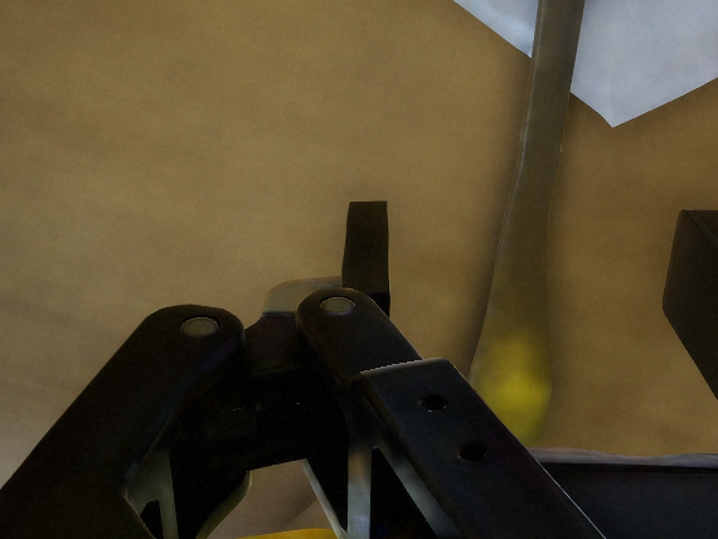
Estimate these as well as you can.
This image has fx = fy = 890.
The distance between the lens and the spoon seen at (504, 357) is 213 millimetres.
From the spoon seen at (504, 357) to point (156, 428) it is 129 millimetres.
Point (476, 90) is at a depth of 177 millimetres.
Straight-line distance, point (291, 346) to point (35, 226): 105 millimetres.
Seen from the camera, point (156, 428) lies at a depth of 98 millimetres.
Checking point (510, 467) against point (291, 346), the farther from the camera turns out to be point (291, 346).
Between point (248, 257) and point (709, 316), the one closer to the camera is point (709, 316).
